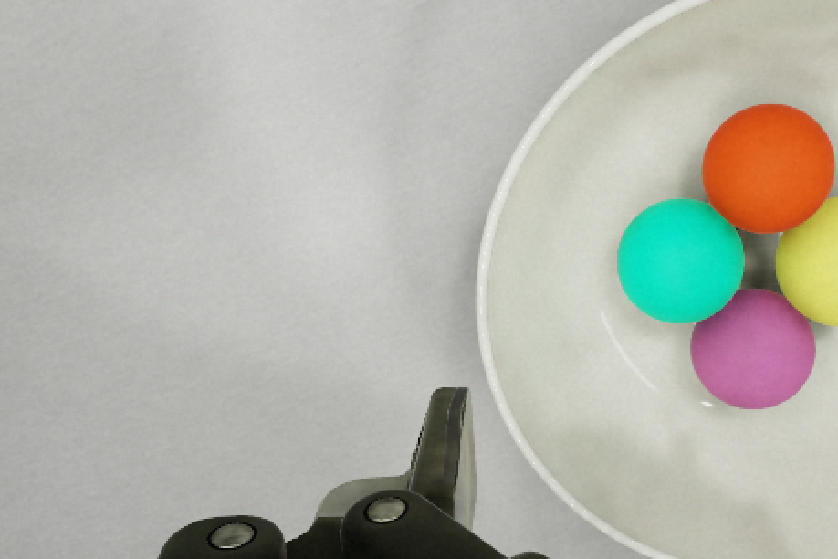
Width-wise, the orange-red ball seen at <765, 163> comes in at 4 centimetres.
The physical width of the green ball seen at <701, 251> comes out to 4 centimetres.
